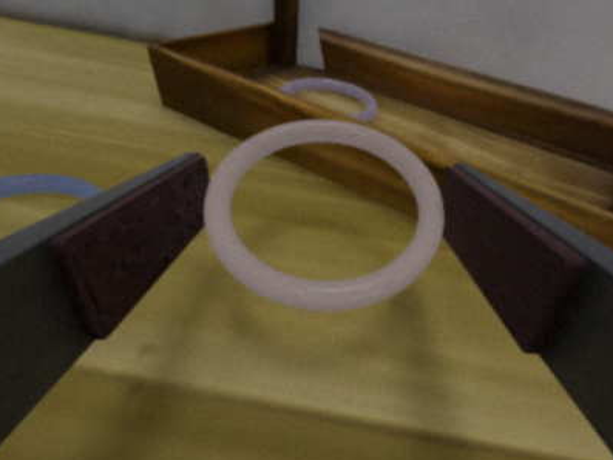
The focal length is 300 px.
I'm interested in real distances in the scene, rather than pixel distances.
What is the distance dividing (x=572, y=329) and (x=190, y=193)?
0.284 ft

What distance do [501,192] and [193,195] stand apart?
0.254 ft

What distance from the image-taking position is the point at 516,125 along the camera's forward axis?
0.218 metres

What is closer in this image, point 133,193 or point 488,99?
point 133,193

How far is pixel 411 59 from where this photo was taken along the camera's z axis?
0.774 feet

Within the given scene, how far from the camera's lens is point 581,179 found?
180mm

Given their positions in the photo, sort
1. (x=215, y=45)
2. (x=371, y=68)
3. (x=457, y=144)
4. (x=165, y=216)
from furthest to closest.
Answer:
(x=371, y=68) → (x=215, y=45) → (x=457, y=144) → (x=165, y=216)

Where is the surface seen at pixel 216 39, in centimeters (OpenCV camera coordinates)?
(-6.1, -13.3, 22.1)

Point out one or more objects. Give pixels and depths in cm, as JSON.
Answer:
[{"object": "pale pink bracelet", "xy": [240, 267], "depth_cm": 7.7}, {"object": "lilac bracelet", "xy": [343, 88], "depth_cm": 24.1}]

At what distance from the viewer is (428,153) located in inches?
5.01

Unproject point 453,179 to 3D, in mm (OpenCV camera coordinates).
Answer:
(42, -14, 82)

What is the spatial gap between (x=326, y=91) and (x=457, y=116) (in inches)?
4.21

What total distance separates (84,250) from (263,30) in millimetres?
261

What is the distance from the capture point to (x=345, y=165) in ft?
0.513

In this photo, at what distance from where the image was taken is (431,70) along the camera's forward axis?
23.2 cm

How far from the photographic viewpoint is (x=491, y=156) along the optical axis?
19.2 cm

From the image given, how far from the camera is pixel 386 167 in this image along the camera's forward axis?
5.62 inches

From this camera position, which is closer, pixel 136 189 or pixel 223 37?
pixel 136 189
